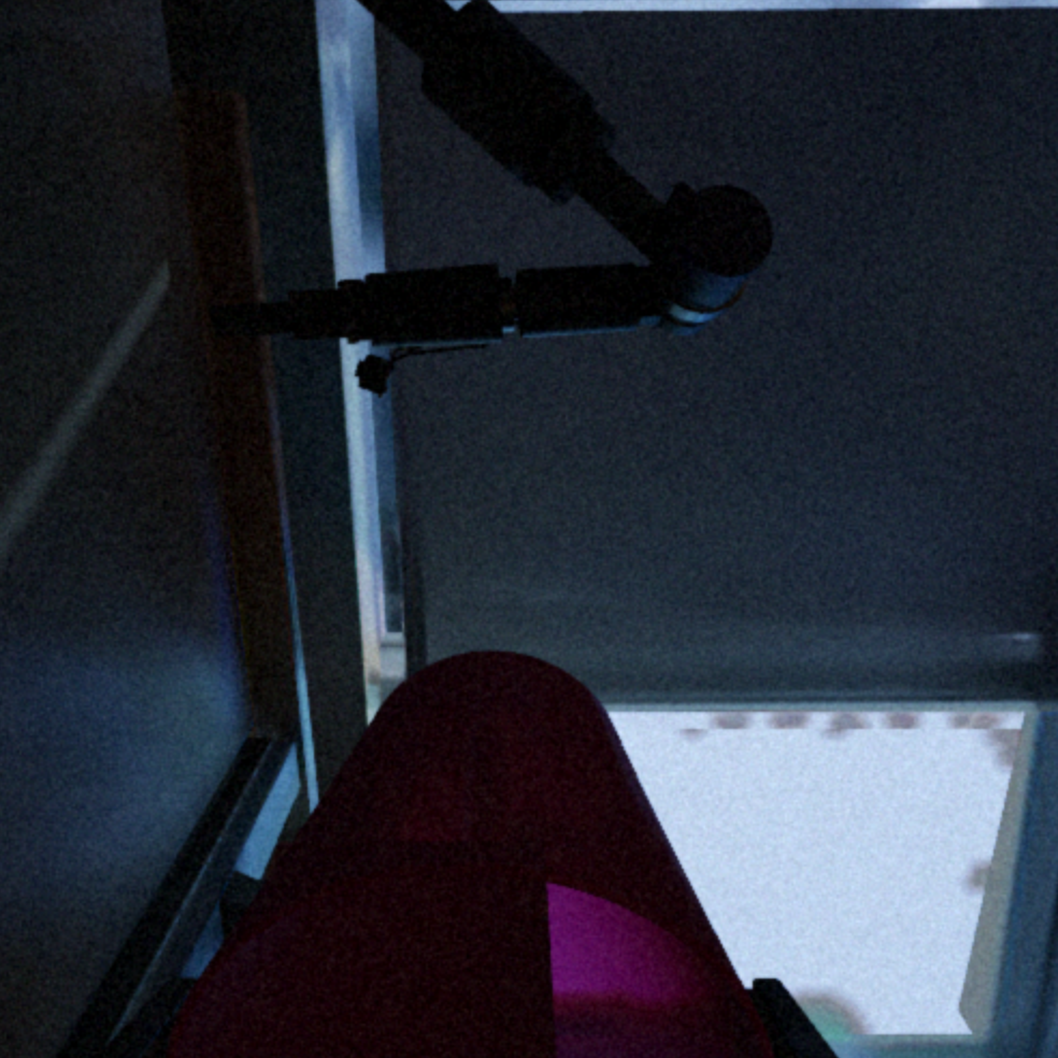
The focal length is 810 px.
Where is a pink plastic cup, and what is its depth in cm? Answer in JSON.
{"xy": [521, 1041], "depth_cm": 15.3}
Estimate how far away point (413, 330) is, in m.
0.50
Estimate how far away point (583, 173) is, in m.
0.54
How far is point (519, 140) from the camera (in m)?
0.53
